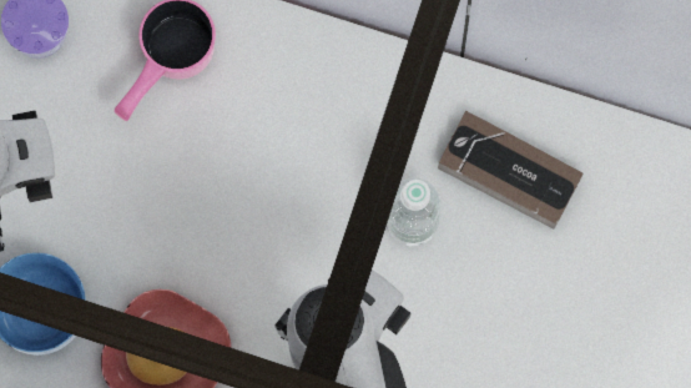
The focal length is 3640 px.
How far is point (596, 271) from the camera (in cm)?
407.5
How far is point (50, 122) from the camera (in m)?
4.135
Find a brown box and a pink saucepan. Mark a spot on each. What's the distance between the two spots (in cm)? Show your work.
Brown box: at (513, 165), depth ≈ 407.0 cm
Pink saucepan: at (183, 38), depth ≈ 414.8 cm
Gap across the image ≈ 39.6 cm
Depth gap = 414.8 - 407.0 = 7.8 cm
Distance = √(gap across the image² + depth gap²) = √(39.6² + 7.8²) = 40.4 cm
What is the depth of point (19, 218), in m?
4.113
